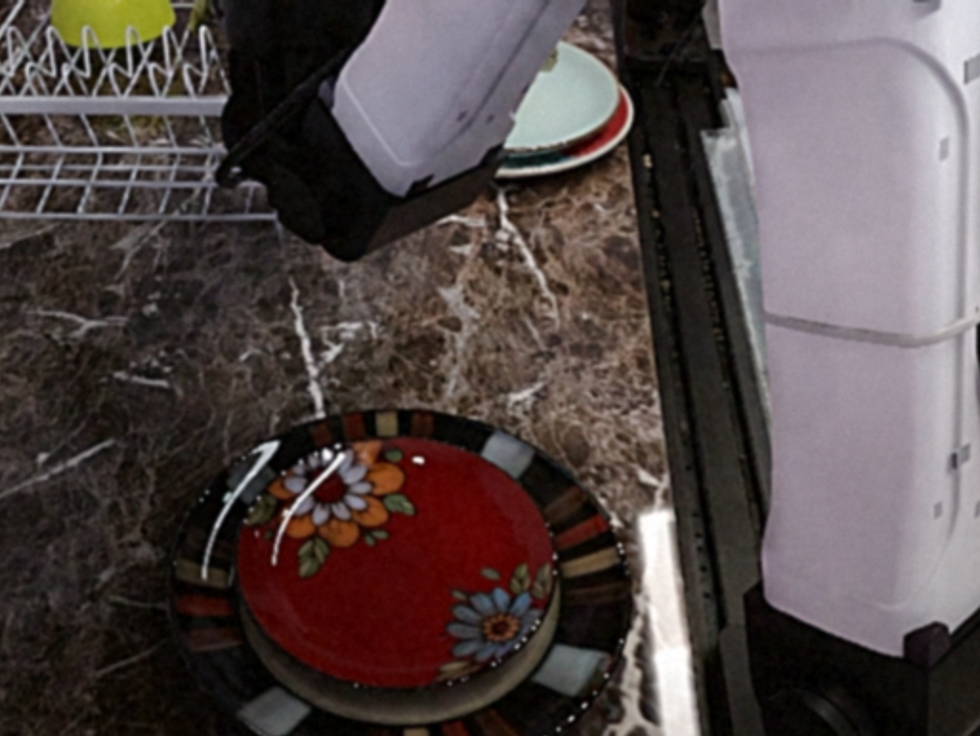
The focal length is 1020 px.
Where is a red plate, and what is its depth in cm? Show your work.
Location: (432, 562)
Edges: (233, 564), (557, 564)
Span in the image = 557 - 233 = 324 px
Physical span ≈ 15.9 cm
Distance from the camera = focal length × physical span / span in the image = 1020 × 15.9 / 324 = 50.1 cm
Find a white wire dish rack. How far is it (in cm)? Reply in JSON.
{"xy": [176, 108], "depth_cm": 64.6}
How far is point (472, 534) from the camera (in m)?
0.529
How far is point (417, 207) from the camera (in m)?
0.426
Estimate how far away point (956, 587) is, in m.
0.301
